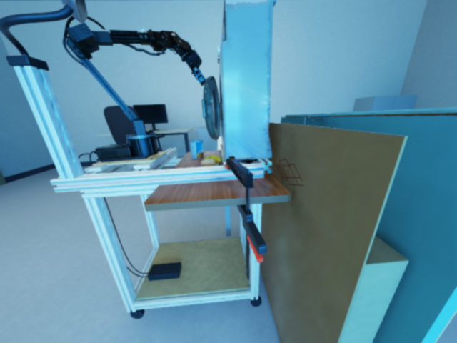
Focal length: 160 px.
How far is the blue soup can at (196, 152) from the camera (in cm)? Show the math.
Actual size ≈ 9.3 cm
Edges: (196, 140), (196, 159)
Size in pixels = 159 - 140 = 19 px
Depth = focal length × actual size / size in pixels = 160 × 9.3 / 19 = 78.3 cm
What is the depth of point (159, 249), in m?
1.014
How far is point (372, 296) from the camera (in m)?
0.273
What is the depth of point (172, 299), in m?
0.739
